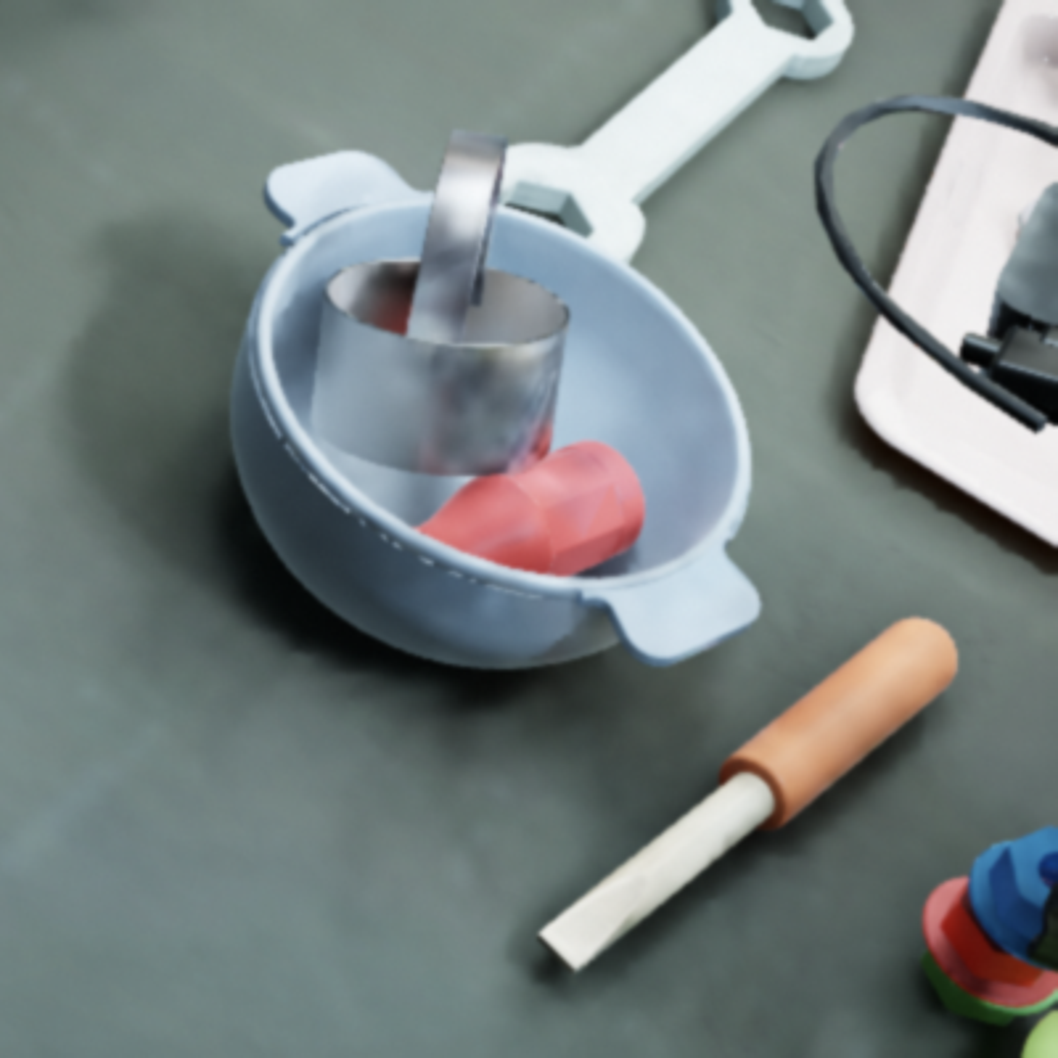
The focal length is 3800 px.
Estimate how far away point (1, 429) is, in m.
0.891
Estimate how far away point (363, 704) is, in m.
0.870
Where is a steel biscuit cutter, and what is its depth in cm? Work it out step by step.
Pixel: (450, 321)
Edges: (422, 473), (471, 132)
Size in pixels = √((471 - 422)² + (473 - 132)²) = 345 px
Real size ≈ 7.8 cm
Depth = focal length × real size / size in pixels = 3800 × 7.8 / 345 = 85.9 cm
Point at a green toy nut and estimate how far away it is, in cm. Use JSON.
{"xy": [940, 982], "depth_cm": 86.3}
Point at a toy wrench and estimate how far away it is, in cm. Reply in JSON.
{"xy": [704, 104], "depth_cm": 103.2}
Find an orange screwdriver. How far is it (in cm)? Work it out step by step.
Pixel: (813, 744)
Edges: (722, 762), (776, 827)
Size in pixels = √((776 - 722)² + (827 - 762)²) = 85 px
Real size ≈ 1.9 cm
Depth = focal length × real size / size in pixels = 3800 × 1.9 / 85 = 84.9 cm
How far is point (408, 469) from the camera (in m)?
0.872
